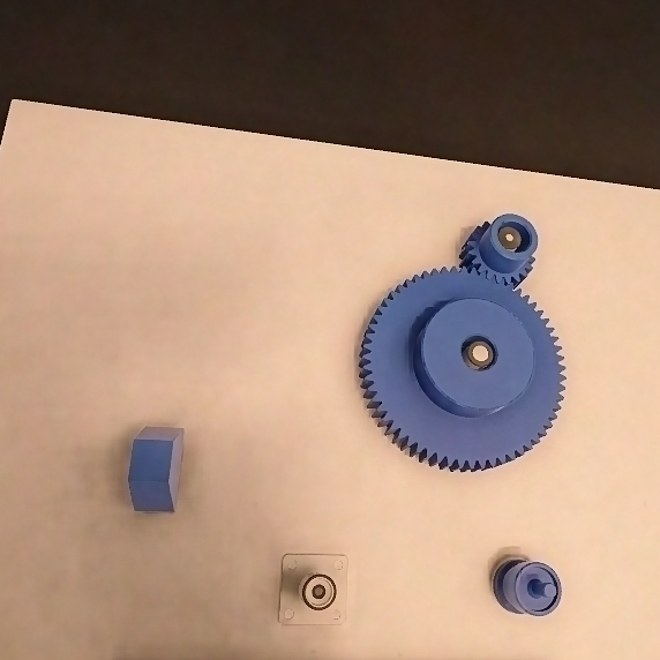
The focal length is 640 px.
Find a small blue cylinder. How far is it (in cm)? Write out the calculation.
Position in the image: (524, 578)
Edge pixels: (492, 583), (561, 591)
Size in the image = √((561 - 492)² + (591 - 583)²) = 69 px
True size ≈ 1.9 cm
Distance from the camera = focal length · true size / size in the image = 640 · 1.9 / 69 = 17.6 cm
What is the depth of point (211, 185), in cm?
20.2
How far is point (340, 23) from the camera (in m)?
0.236
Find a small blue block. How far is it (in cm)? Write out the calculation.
Position in the image: (148, 458)
Edge pixels: (149, 512), (159, 427)
Size in the image = √((159 - 149)² + (512 - 427)²) = 86 px
True size ≈ 2.1 cm
Distance from the camera = focal length · true size / size in the image = 640 · 2.1 / 86 = 15.6 cm
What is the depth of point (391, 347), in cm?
18.7
